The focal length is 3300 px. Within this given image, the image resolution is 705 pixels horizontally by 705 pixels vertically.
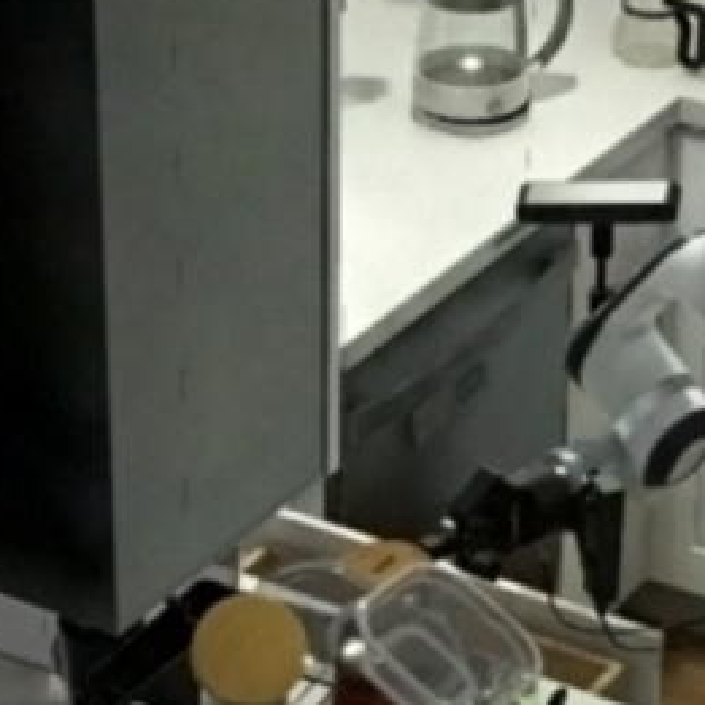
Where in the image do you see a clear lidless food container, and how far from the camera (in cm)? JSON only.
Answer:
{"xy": [465, 636], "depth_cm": 305.4}

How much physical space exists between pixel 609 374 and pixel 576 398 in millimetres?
1197

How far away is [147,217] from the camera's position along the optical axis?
257.3 centimetres

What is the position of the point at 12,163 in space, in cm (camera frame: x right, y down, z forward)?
(-26.2, -14.6, 254.8)

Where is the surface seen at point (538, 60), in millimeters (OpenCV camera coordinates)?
(252, -395, 4538)

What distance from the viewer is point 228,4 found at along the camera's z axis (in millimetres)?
2595

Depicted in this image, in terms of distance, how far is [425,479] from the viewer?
4245mm

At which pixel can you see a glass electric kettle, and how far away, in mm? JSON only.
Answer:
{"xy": [474, 6], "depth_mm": 4390}

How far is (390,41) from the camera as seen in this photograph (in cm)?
475.0

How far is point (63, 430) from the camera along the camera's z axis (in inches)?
103.77

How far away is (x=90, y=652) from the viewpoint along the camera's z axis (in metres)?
3.148

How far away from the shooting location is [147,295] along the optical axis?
2.602 m

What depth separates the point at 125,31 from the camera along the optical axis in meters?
2.481

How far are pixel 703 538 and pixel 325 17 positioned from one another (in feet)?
7.514

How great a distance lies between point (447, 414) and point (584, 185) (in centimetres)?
73.1

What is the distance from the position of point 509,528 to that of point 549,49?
51.53 inches
